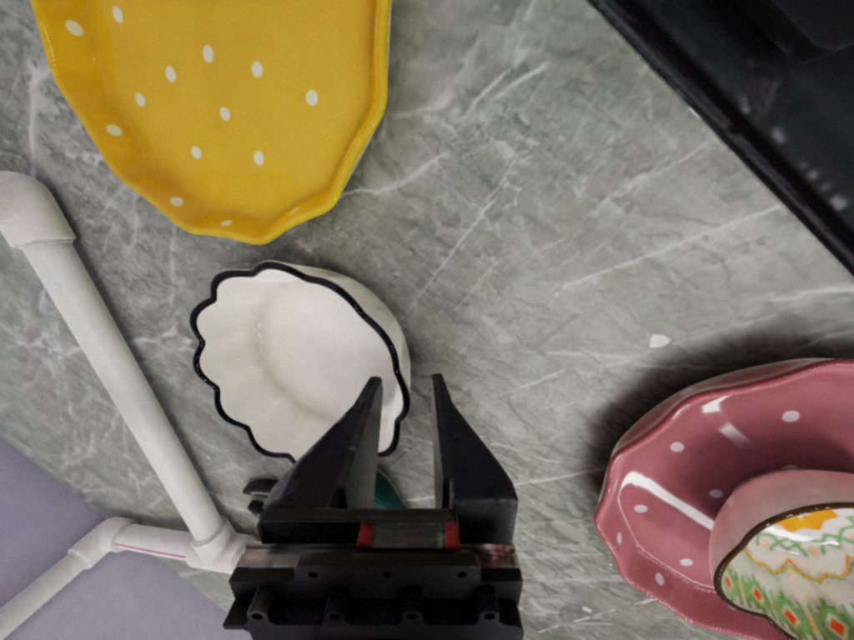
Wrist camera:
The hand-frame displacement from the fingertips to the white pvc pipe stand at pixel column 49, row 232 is twenty-six centimetres left, eight centimetres up and eight centimetres forward.
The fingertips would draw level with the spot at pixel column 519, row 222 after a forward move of two centimetres.
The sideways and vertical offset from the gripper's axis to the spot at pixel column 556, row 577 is twelve centimetres right and eighteen centimetres down.
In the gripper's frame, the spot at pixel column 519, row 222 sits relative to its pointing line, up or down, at nine centimetres up.
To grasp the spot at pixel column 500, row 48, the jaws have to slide right.
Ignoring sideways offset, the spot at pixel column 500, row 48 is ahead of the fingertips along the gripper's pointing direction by three centimetres.
